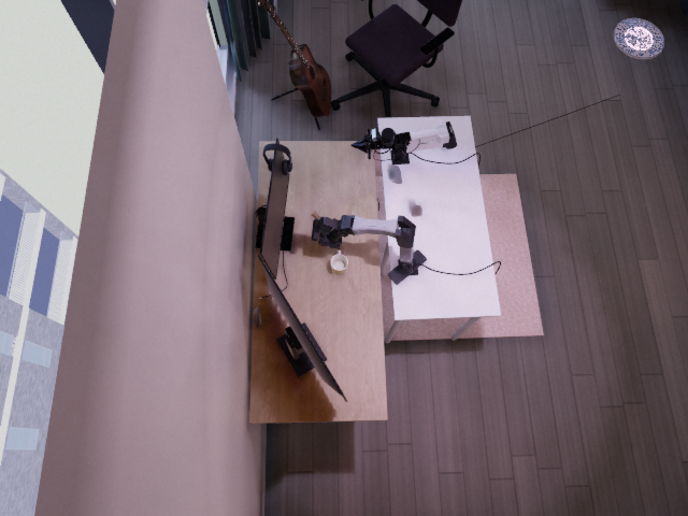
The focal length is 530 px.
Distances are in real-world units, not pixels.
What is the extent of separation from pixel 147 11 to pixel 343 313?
163.9cm

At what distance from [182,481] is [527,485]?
7.470 feet

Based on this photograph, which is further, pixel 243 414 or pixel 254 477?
pixel 254 477

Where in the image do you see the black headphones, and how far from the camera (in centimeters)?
[280, 147], 226.6 centimeters

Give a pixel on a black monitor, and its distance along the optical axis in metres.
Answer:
(277,230), 2.381 metres

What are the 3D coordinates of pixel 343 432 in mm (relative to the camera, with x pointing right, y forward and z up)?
(-3, 2989, -980)

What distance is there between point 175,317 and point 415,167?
179.3 cm

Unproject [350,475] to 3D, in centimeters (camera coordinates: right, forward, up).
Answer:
(3.8, 291.4, -119.1)

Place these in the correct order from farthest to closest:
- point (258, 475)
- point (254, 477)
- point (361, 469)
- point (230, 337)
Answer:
point (361, 469) > point (258, 475) > point (254, 477) > point (230, 337)

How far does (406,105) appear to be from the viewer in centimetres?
375.2

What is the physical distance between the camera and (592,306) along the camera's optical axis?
10.792ft

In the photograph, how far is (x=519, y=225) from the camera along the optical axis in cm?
345.0

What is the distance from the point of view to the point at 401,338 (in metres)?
3.172

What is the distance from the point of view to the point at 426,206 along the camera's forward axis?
266.6 centimetres

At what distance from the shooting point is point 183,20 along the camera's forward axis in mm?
1329

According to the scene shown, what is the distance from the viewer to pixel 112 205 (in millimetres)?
869

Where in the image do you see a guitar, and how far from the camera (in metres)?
[303,77], 3.297 metres

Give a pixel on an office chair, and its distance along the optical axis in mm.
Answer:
(404, 38), 3341 mm

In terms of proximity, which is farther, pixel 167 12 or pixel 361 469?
pixel 361 469

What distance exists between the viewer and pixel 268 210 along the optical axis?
2.174 meters

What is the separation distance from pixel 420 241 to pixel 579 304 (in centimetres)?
133.6
